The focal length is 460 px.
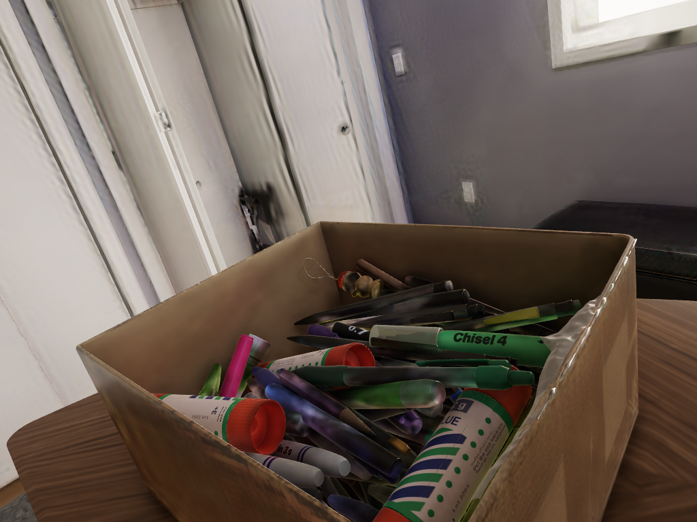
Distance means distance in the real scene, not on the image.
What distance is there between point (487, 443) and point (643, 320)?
22.3 cm

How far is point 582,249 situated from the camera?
0.803ft

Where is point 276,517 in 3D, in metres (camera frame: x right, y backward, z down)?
(-0.022, -0.142, 0.080)

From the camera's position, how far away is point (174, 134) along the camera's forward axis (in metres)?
1.798

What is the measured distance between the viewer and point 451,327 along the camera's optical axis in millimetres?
272

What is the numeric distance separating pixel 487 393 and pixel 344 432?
6.7 centimetres

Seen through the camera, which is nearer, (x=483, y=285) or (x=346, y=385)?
(x=346, y=385)

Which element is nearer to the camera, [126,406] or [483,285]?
[126,406]

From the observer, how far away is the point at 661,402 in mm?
265

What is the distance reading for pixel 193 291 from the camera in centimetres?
30.1

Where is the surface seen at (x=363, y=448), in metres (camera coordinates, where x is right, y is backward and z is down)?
(0.007, -0.199, 0.082)

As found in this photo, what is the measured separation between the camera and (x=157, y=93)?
5.705 feet

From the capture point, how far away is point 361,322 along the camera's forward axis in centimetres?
31.9

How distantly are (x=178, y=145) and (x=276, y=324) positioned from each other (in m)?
1.664

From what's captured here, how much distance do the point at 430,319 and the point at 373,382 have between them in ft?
0.249

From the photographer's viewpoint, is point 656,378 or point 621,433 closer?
point 621,433

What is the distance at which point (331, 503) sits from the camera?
208mm
